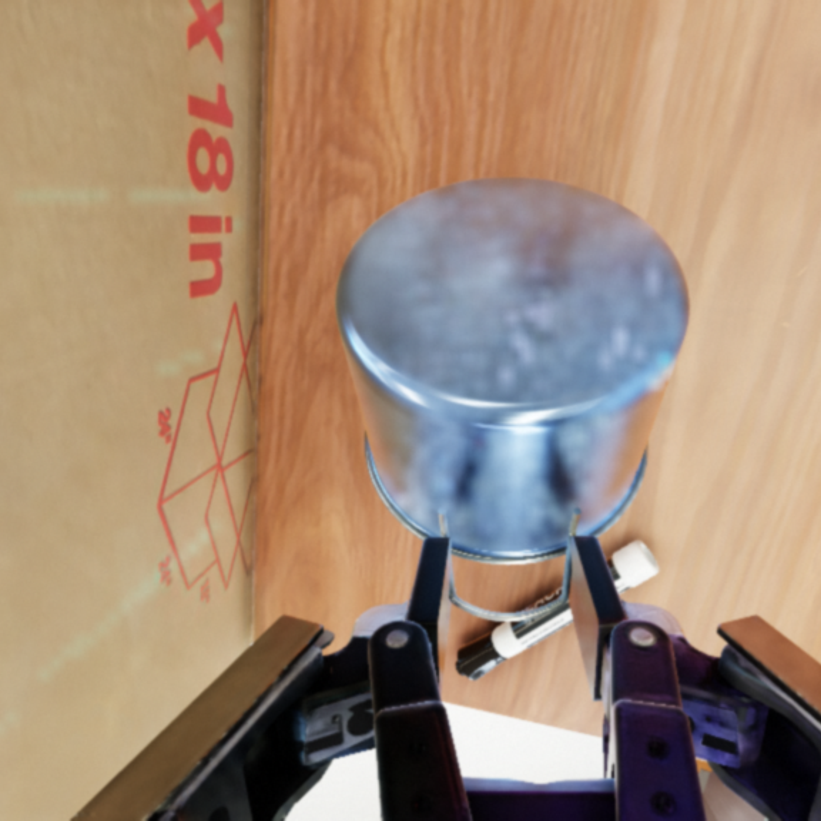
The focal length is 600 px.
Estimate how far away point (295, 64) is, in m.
0.255
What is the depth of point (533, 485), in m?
0.145
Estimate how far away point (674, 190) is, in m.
0.249
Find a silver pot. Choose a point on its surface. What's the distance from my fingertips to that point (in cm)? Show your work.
Where the fingertips would meet: pixel (509, 563), depth ≈ 16.6 cm
Silver pot: pixel (530, 278), depth ≈ 14.8 cm
Ahead = object depth − fingertip depth = 14.8 − 16.6 = -1.8 cm
Right of the fingertips ≈ 0.4 cm
Down from the fingertips ≈ -7.5 cm
Total distance = √(ahead² + right² + down²) = √((-1.8)² + 0.4² + (-7.5)²) = 7.7 cm
